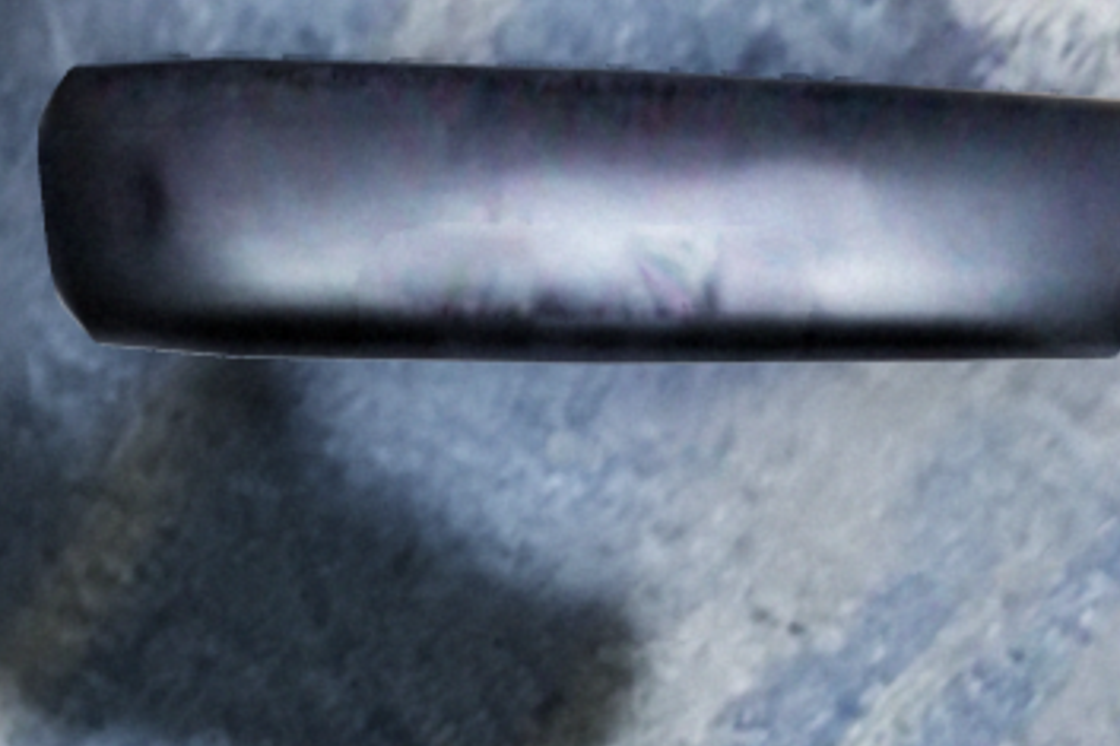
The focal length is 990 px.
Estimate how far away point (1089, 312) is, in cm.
15.8
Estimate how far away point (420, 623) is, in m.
0.186
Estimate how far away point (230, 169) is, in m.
0.143
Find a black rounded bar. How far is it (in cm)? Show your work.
Position in the image: (322, 169)
Edge pixels: (606, 364), (614, 70)
Size in pixels = sqrt((614 - 606)**2 + (364 - 70)**2) = 294 px
Actual size ~ 4.4 cm
Depth = focal length * actual size / size in pixels = 990 * 4.4 / 294 = 14.8 cm
